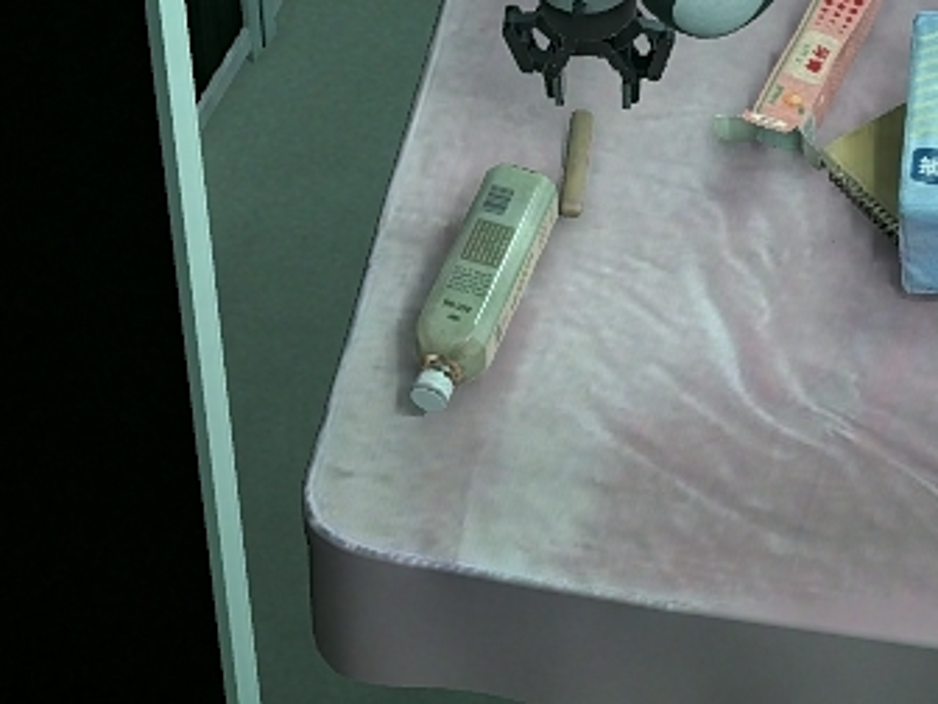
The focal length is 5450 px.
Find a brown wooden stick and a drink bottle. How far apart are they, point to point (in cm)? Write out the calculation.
Brown wooden stick: at (576, 177), depth: about 438.3 cm
Drink bottle: at (453, 303), depth: about 424.9 cm
Difference in the image plane: about 13.7 cm
Depth difference = 438.3 - 424.9 = 13.4 cm
Distance = sqrt(difference in the image plane^2 + depth difference^2) = sqrt(13.7^2 + 13.4^2) = 19.2 cm
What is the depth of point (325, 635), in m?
4.275
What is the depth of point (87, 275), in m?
3.669
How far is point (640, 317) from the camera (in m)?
4.313
